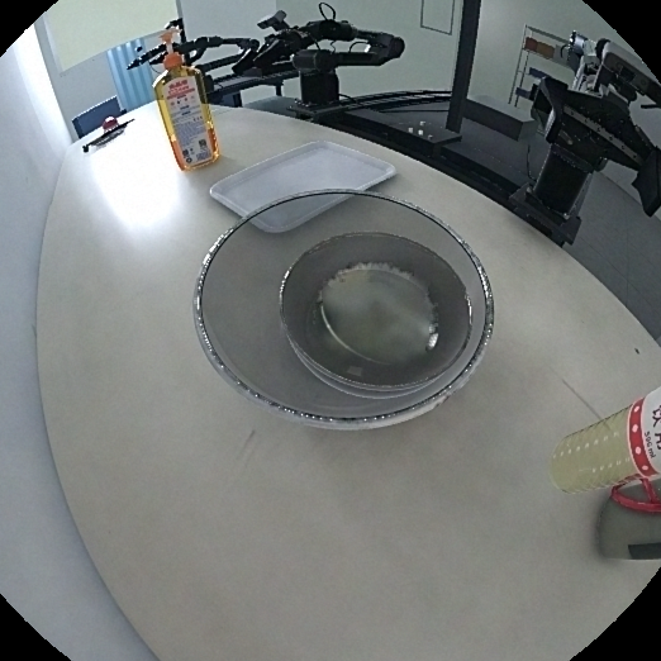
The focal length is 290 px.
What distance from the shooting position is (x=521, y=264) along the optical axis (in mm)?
313

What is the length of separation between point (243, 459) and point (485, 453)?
0.194m

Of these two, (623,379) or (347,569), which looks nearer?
(347,569)

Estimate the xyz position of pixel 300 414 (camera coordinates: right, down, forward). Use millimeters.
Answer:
(-15, 43, 142)

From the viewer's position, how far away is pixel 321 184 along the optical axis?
0.394 m

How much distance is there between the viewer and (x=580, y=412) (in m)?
0.208

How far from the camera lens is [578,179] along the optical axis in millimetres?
259

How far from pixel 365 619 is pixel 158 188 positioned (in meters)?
0.666

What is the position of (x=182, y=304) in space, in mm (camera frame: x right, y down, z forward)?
(-158, -27, 279)

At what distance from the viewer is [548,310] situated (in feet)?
0.898

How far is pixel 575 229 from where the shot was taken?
32.4cm

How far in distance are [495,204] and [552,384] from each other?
30.8 centimetres

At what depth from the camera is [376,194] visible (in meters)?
0.248

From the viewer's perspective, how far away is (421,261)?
0.229 m

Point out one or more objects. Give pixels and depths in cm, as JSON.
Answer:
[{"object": "small grey bowl", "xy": [405, 337], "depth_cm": 21.5}, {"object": "water bottle", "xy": [605, 451], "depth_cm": 12.0}, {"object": "orange soap bottle", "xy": [185, 95], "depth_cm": 33.3}]

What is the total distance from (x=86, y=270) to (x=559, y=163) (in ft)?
2.334

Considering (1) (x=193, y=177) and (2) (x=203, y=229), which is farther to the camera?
(1) (x=193, y=177)

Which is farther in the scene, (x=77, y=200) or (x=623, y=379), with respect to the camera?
(x=77, y=200)
